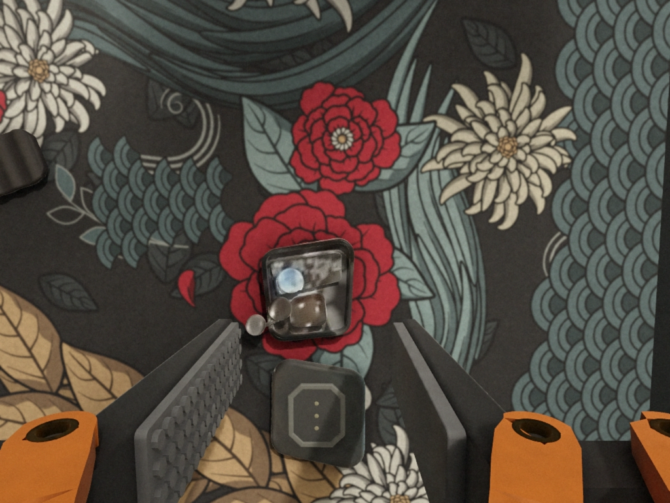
Question: 8 centimeters of clearance, enough for the small square case at x=290, y=275? Return a boolean.
Answer: True

Question: Teleop here, how wide is the dark grey square watch at x=330, y=417 so I can set the jaws? Reply in plain English.
Answer: Somewhere near 3.7 centimeters.

Question: Kindly provide the distance between the small square case at x=290, y=275 and the dark grey square watch at x=330, y=417. Reply in plain English.
Answer: Looks like 6.0 centimeters.

Question: How far is the small square case at x=290, y=275 from me, looking through this camera? Reply in plain English.
Answer: Its depth is about 15.6 centimeters.

Question: Estimate depth: the dark grey square watch at x=330, y=417. Reply in plain English.
Answer: Approximately 16.5 centimeters.

